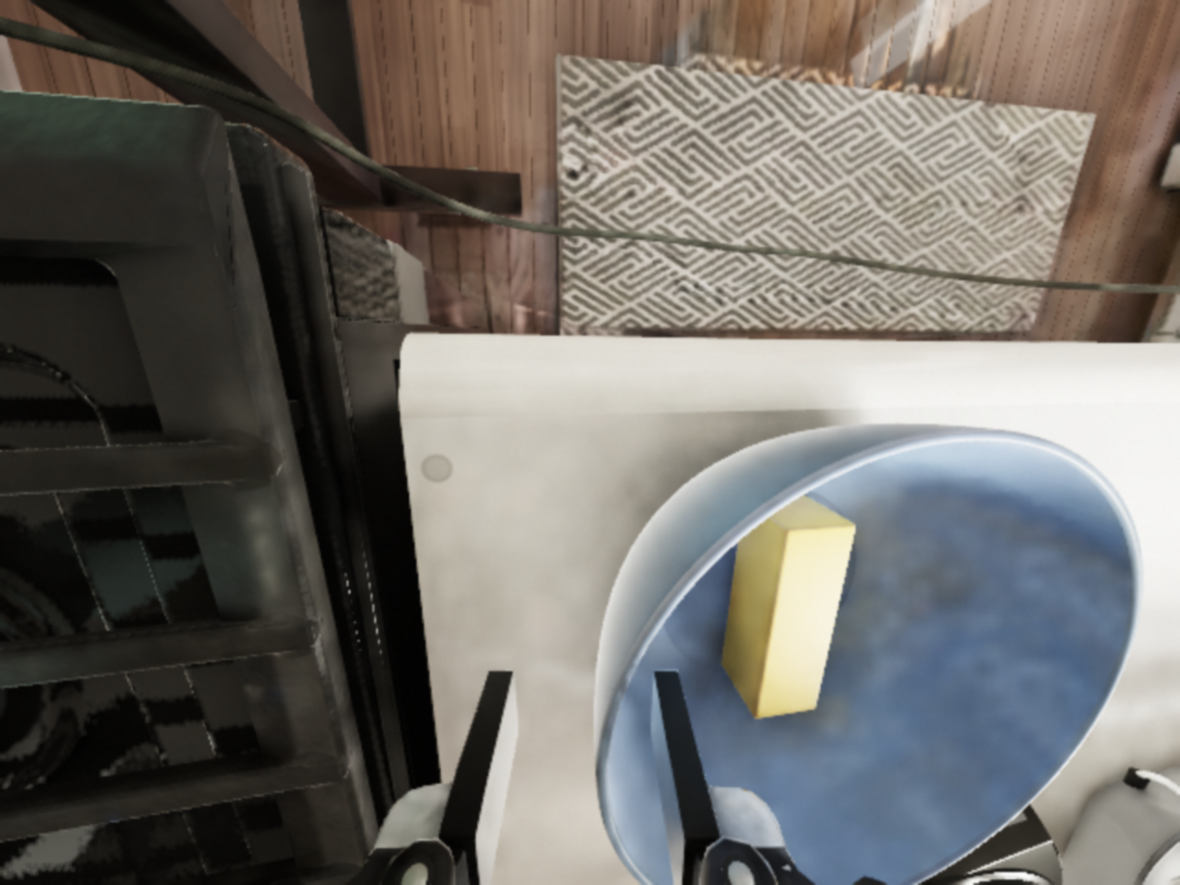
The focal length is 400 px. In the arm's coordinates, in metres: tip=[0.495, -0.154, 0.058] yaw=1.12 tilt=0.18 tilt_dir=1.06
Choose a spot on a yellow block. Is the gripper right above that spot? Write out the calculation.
Yellow block: pixel (767, 583)
Going straight down, the gripper lands at: (562, 584)
Offset right in the image: about 0.072 m
Offset up in the image: about 0.010 m
Image right, in the arm's axes = (cos(yaw), sin(yaw)) = (cos(1.12), sin(1.12)) = (0.436, 0.900)
Image up, in the arm's axes = (-sin(yaw), cos(yaw)) = (-0.900, 0.436)
Move = offset right * image right + offset up * image up = 0.072 * (0.436, 0.900) + 0.010 * (-0.900, 0.436) = (0.022, 0.069) m
Target = tip + move = (0.495, -0.154) + (0.022, 0.069) = (0.517, -0.085) m
Distance to move = sqrt(0.022^2 + 0.069^2) = 0.072 m
Lined up (within 0.02 m)? 0.072 >= 0.02, so no
